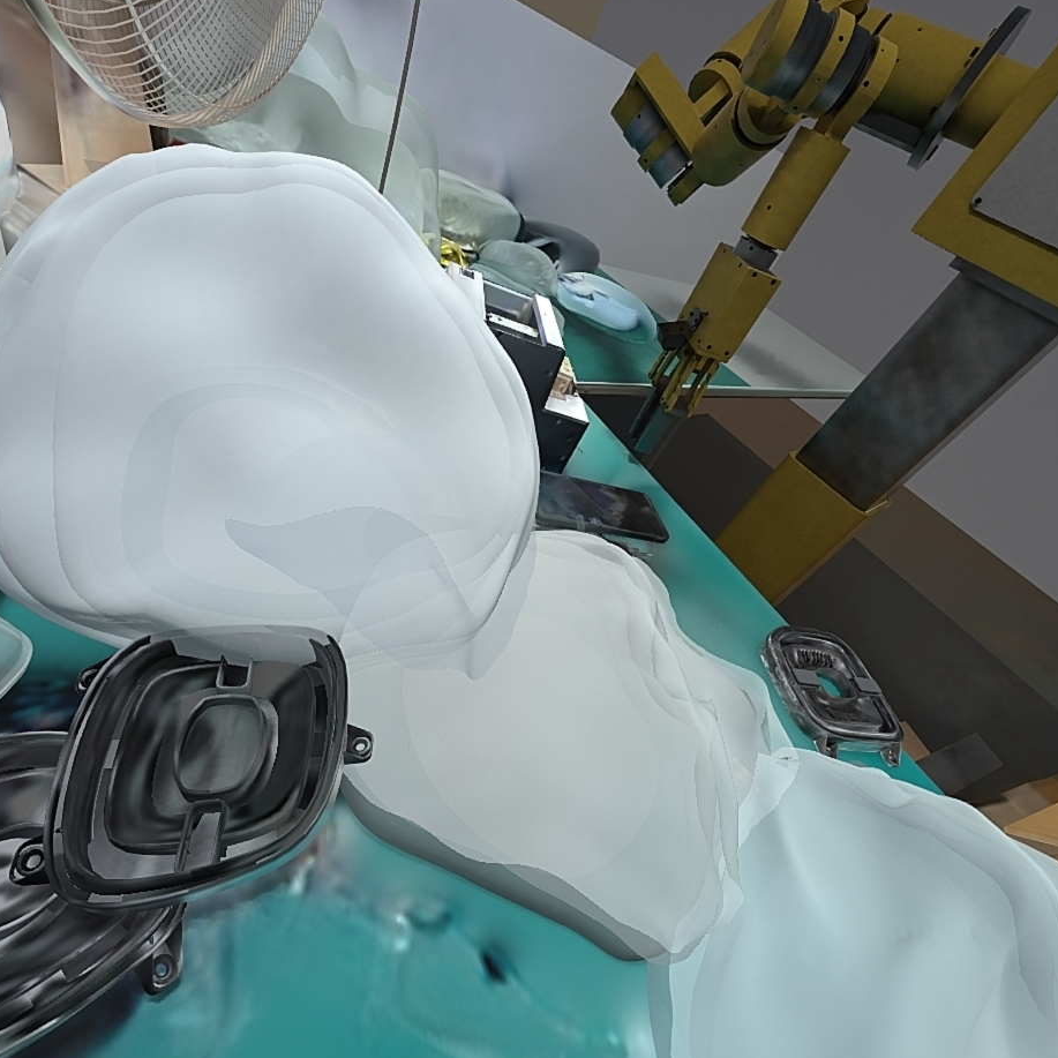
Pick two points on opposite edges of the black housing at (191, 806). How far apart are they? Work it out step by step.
Real span ≈ 11.1 cm
Edges: (191, 656), (191, 900)
Apparent span = 900 − 656 = 244 px
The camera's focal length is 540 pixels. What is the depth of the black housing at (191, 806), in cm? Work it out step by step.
Distance from the camera = focal length × real span ÷ apparent span = 540 × 11.1 ÷ 244 = 24.6 cm
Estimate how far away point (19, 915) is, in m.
0.208
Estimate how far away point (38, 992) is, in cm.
19.5
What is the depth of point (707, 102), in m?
0.679
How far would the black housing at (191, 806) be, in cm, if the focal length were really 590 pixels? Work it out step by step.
Distance from the camera = focal length × real span ÷ apparent span = 590 × 11.1 ÷ 244 = 26.8 cm
